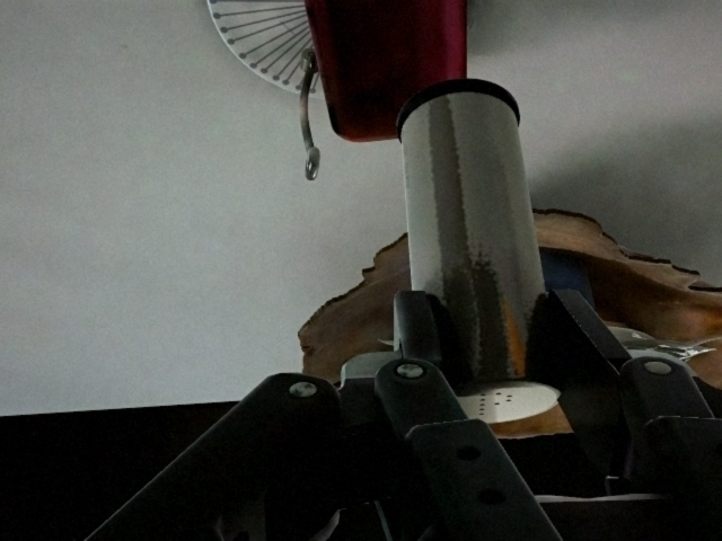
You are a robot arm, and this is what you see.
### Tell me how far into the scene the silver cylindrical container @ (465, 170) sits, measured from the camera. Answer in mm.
Close to 174 millimeters.

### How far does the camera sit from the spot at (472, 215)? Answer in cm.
That's 16.8 centimeters.

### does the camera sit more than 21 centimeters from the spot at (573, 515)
No

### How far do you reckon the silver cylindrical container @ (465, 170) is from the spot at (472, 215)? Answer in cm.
roughly 1.3 centimeters

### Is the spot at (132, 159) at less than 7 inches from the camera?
No

